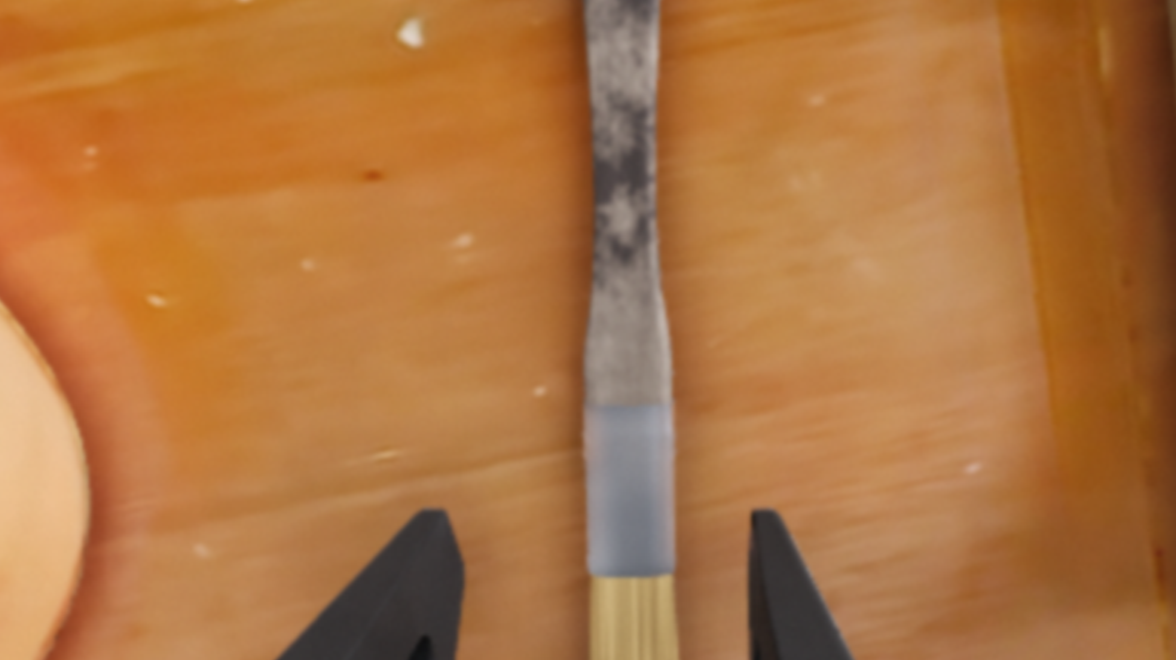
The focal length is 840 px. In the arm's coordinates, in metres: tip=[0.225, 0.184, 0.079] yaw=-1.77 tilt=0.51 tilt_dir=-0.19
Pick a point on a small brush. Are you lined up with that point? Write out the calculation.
Small brush: at (627, 456)
Where the gripper would land: (615, 494)
Offset right in the picture ≈ 0.002 m
Offset up in the picture ≈ 0.005 m
Picture right, in the arm's axes = (cos(yaw), sin(yaw)) = (cos(-1.77), sin(-1.77)) = (-0.198, -0.980)
Picture up, in the arm's axes = (-sin(yaw), cos(yaw)) = (0.980, -0.198)
Move = offset right × picture right + offset up × picture up = 0.002 × (-0.198, -0.980) + 0.005 × (0.980, -0.198) = (0.005, -0.003) m
Target = tip + move = (0.225, 0.184) + (0.005, -0.003) = (0.230, 0.181) m
Distance to move = √(0.005² + (-0.003)²) = 0.006 m
Lined up (within 0.02 m)? 0.006 < 0.02, so yes
